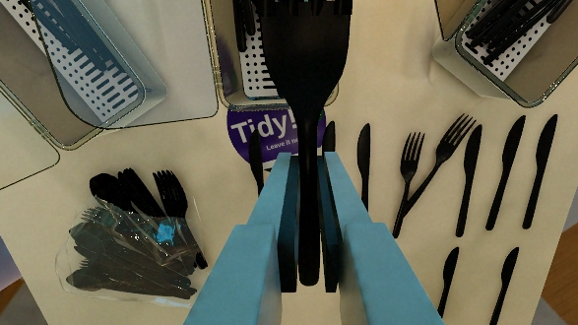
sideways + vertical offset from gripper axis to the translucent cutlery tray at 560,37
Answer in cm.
25.0 cm to the right, 5.6 cm up.
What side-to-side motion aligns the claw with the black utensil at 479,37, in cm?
18.1 cm to the right.
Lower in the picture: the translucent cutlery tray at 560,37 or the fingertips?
The fingertips.
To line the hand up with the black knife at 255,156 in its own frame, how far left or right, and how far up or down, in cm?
6.4 cm to the left, 7.2 cm down.
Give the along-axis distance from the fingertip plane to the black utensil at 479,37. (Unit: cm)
21.5 cm.
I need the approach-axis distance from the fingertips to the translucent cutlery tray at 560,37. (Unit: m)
0.197 m.
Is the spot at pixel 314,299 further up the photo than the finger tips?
No.
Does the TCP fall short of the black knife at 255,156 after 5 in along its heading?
Yes.
